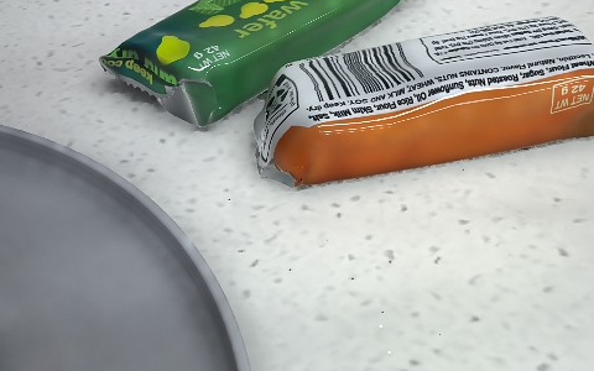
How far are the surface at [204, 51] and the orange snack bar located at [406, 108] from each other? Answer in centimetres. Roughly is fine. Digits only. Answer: 7
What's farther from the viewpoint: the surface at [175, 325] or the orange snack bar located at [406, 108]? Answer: orange snack bar located at [406, 108]
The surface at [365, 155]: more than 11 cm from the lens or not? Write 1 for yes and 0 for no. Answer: 1
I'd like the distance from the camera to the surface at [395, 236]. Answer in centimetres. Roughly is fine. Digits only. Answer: 25
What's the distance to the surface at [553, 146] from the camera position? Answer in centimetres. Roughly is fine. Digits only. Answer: 28
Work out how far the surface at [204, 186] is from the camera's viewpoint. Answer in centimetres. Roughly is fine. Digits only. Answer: 27
